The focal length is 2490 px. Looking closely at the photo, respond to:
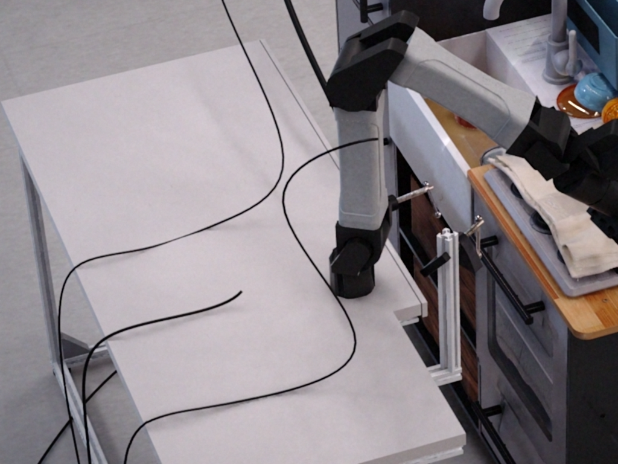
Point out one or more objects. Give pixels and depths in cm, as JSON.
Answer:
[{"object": "translucent orange-brown disc", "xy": [569, 104], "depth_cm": 372.2}, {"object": "faucet lever", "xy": [572, 69], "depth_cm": 373.5}, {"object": "faucet spout", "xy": [558, 35], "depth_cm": 374.0}]

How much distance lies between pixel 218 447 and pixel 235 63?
0.860 metres

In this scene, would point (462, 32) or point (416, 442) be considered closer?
point (416, 442)

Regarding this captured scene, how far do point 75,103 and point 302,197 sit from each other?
0.430 metres

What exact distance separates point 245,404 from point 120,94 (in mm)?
740

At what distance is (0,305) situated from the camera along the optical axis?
14.024 ft

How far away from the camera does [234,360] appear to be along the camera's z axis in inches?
129.55

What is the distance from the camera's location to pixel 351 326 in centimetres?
319.5

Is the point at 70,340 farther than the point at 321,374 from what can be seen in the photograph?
Yes

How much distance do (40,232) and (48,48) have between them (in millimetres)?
1018

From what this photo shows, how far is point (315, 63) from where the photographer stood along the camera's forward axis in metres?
3.570

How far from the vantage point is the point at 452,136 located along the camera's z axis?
3.864 m

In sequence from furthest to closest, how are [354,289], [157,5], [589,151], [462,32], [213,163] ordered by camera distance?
[157,5]
[462,32]
[213,163]
[354,289]
[589,151]

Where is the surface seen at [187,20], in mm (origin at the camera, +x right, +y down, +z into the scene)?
(-240, -420, 4942)

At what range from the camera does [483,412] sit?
3.780 meters

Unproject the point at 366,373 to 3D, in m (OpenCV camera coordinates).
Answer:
(0.075, 0.185, 3.257)

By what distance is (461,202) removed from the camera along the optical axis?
145.23 inches

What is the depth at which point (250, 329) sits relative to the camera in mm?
3339
